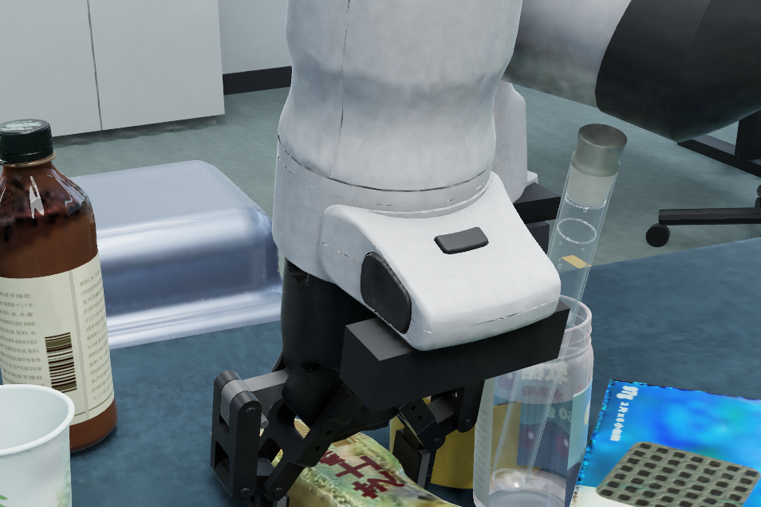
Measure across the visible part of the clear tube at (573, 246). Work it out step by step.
Real size ≈ 2.0 cm
Opposite edges: (550, 240), (595, 252)
Size in the image = √((595 - 550)² + (252 - 240)²) = 47 px
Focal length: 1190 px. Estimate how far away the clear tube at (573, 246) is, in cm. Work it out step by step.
Depth = focal length × real size / size in the image = 1190 × 2.0 / 47 = 50.6 cm
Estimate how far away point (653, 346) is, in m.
0.81
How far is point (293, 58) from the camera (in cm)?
45.2
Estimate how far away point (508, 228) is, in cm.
46.4
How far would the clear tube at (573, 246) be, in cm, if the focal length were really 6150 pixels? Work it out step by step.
Depth = focal length × real size / size in the image = 6150 × 2.0 / 47 = 261.7 cm
